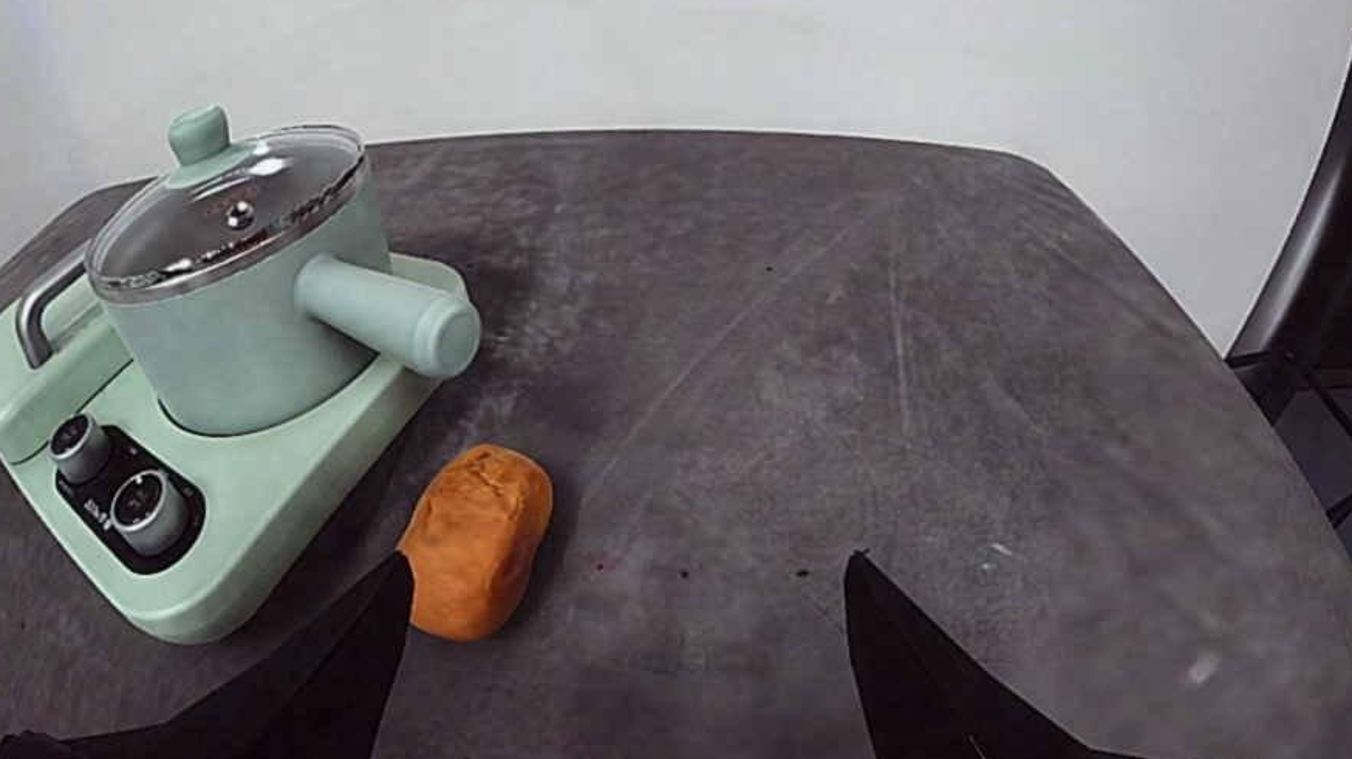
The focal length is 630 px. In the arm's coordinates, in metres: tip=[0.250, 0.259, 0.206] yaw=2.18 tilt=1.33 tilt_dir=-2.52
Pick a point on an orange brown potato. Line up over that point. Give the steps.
Orange brown potato: at (455, 538)
Where the gripper would land: (643, 741)
Offset right in the image ≈ -0.068 m
Offset up in the image ≈ 0.058 m
Image right, in the arm's axes = (cos(yaw), sin(yaw)) = (cos(2.18), sin(2.18)) = (-0.572, 0.820)
Image up, in the arm's axes = (-sin(yaw), cos(yaw)) = (-0.820, -0.572)
Move = offset right × image right + offset up × image up = -0.068 × (-0.572, 0.820) + 0.058 × (-0.820, -0.572) = (-0.009, -0.089) m
Goal = tip + move = (0.250, 0.259) + (-0.009, -0.089) = (0.241, 0.170) m
Distance to move = √((-0.009)² + (-0.089)²) = 0.089 m
Lined up already (within 0.02 m)? 0.089 ≥ 0.02, so no
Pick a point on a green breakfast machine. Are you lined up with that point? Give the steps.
Green breakfast machine: at (160, 563)
Where the gripper would land: (643, 741)
Offset right in the image ≈ -0.198 m
Offset up in the image ≈ 0.027 m
Image right, in the arm's axes = (cos(yaw), sin(yaw)) = (cos(2.18), sin(2.18)) = (-0.572, 0.820)
Image up, in the arm's axes = (-sin(yaw), cos(yaw)) = (-0.820, -0.572)
Move = offset right × image right + offset up × image up = -0.198 × (-0.572, 0.820) + 0.027 × (-0.820, -0.572) = (0.091, -0.178) m
Goal = tip + move = (0.250, 0.259) + (0.091, -0.178) = (0.341, 0.081) m
Distance to move = √(0.091² + (-0.178)²) = 0.200 m
Lined up (within 0.02 m)? 0.200 ≥ 0.02, so no
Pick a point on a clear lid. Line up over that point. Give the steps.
Clear lid: at (293, 176)
Where the gripper would land: (643, 741)
Offset right in the image ≈ -0.151 m
Offset up in the image ≈ 0.165 m
Image right, in the arm's axes = (cos(yaw), sin(yaw)) = (cos(2.18), sin(2.18)) = (-0.572, 0.820)
Image up, in the arm's axes = (-sin(yaw), cos(yaw)) = (-0.820, -0.572)
Move = offset right × image right + offset up × image up = -0.151 × (-0.572, 0.820) + 0.165 × (-0.820, -0.572) = (-0.049, -0.218) m
Goal = tip + move = (0.250, 0.259) + (-0.049, -0.218) = (0.201, 0.041) m
Distance to move = √((-0.049)² + (-0.218)²) = 0.223 m
Lined up already (within 0.02 m)? 0.223 ≥ 0.02, so no
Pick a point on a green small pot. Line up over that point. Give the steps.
Green small pot: at (217, 319)
Where the gripper would land: (643, 741)
Offset right in the image ≈ -0.172 m
Offset up in the image ≈ 0.108 m
Image right, in the arm's axes = (cos(yaw), sin(yaw)) = (cos(2.18), sin(2.18)) = (-0.572, 0.820)
Image up, in the arm's axes = (-sin(yaw), cos(yaw)) = (-0.820, -0.572)
Move = offset right × image right + offset up × image up = -0.172 × (-0.572, 0.820) + 0.108 × (-0.820, -0.572) = (0.010, -0.203) m
Goal = tip + move = (0.250, 0.259) + (0.010, -0.203) = (0.260, 0.056) m
Distance to move = √(0.010² + (-0.203)²) = 0.203 m
Lined up already (within 0.02 m)? 0.203 ≥ 0.02, so no
